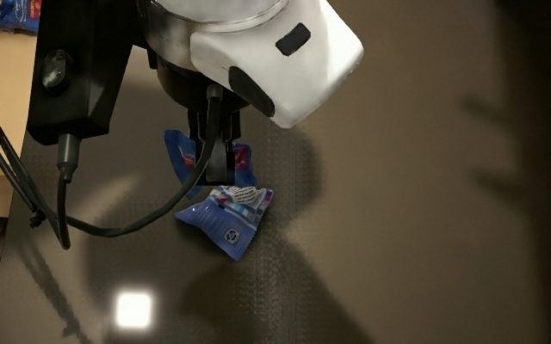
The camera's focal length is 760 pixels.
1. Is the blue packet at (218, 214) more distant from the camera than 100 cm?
no
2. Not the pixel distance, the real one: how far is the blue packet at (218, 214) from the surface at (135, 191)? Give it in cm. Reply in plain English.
approx 8.2 cm
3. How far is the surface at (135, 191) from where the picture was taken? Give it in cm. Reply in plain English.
Looks like 66.1 cm.
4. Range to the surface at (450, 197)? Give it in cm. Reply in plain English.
It's 68.8 cm away.
